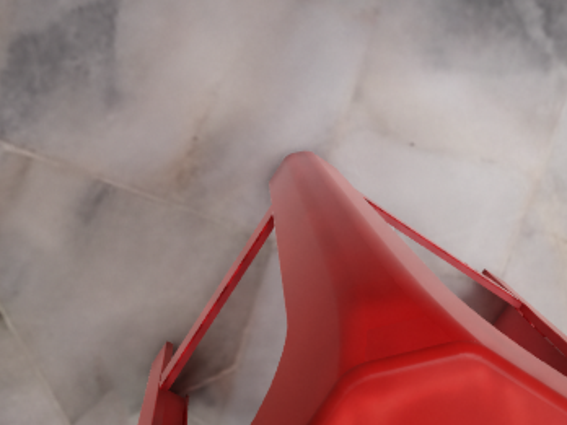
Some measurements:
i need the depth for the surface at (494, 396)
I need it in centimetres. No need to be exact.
about 17 cm
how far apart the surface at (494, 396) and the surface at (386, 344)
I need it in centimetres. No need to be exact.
about 4 cm
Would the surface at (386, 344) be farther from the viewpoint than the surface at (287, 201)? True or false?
false
